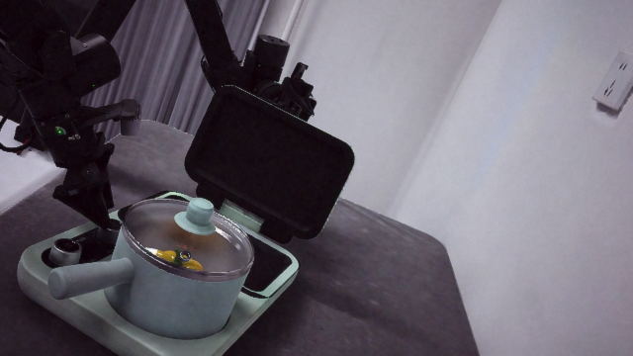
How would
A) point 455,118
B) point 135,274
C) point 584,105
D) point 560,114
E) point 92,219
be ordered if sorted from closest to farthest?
1. point 135,274
2. point 92,219
3. point 584,105
4. point 560,114
5. point 455,118

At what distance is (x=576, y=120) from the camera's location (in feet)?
3.400

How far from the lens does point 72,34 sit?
95.33 inches

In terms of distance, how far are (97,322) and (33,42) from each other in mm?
307

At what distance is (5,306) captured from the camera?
2.275ft

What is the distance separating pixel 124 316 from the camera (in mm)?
668

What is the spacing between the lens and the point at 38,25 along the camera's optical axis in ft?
2.054

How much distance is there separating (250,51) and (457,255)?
2.068ft

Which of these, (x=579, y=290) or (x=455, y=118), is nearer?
(x=579, y=290)

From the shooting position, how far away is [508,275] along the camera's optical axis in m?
1.048

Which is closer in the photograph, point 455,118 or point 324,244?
point 324,244

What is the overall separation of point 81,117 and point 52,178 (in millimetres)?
332

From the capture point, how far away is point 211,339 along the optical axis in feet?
2.277

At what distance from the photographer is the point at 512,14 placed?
167.1 cm

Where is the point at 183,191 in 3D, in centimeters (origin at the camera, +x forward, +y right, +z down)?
(114.3, -25.2, 2.5)

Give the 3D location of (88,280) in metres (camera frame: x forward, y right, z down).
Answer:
(0.605, -0.228, 0.103)

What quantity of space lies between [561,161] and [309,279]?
0.474m
